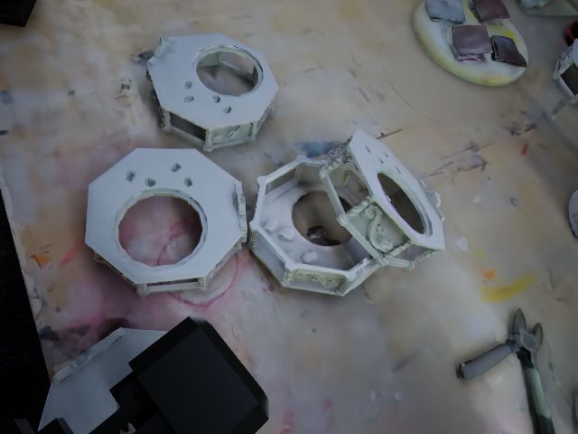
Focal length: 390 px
Report the depth value at the cutting pliers at (471, 369). [centimetres] A rough figure will do. Digits only. Answer: 33
Depth check: is the surface at (542, 412) in front of the surface at (337, 41) from the camera's point of view? Answer: Yep
The small mauve square at (511, 53) — depth in centimetres? A rough figure will do. Digits only. Answer: 52
Has the surface at (347, 61) got more than 30 centimeters of space between it and the camera? Answer: Yep
How much distance separates the camera from the surface at (192, 130) in centimetres? A rough figure will do. Digits only. Answer: 39
For this image, determine the depth of the surface at (264, 398). [centimetres] A rough figure will do. Digits only. Answer: 18
